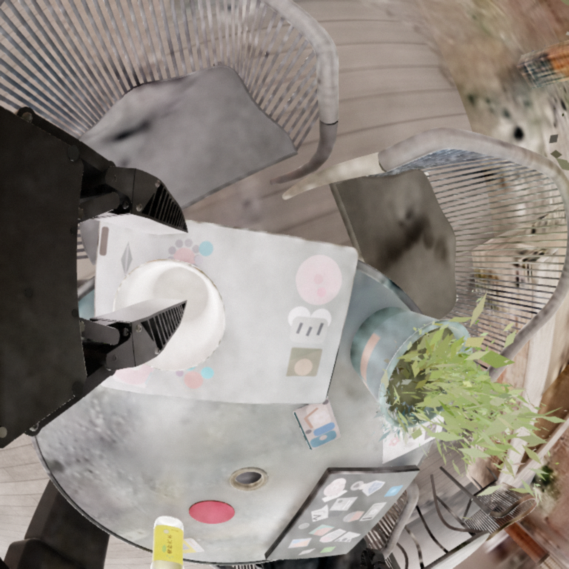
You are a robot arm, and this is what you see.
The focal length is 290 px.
Ignoring left-right and up-down, how far ahead of the fingers along the tool axis is the green plant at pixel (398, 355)?
[A] 2 centimetres
[B] 3 centimetres
[C] 11 centimetres
[D] 6 centimetres
C
Compute the left/right, up/down and forward/back components of the move to the spot at pixel (313, 345), in the hand frame.
[A] left 9 centimetres, then down 10 centimetres, then forward 17 centimetres
[B] right 9 centimetres, then up 10 centimetres, then forward 17 centimetres
[C] left 9 centimetres, then up 10 centimetres, then forward 17 centimetres
[D] right 9 centimetres, then down 10 centimetres, then forward 17 centimetres
D
In the wrist view, how should the gripper be shifted to sit in line with the green plant?
[A] right 18 centimetres, then up 9 centimetres
[B] left 18 centimetres, then up 9 centimetres
[C] right 18 centimetres, then down 9 centimetres
[D] left 18 centimetres, then down 9 centimetres
C
Tell me the horizontal and vertical moves to align the end effector with the spot at pixel (335, 317).
[A] left 12 centimetres, then up 6 centimetres
[B] right 12 centimetres, then down 6 centimetres
[C] right 12 centimetres, then up 6 centimetres
[D] left 12 centimetres, then down 6 centimetres
B
Going 7.2 centimetres along the direction the fingers point: short of the spot at pixel (335, 317) still?
[A] No
[B] Yes
B
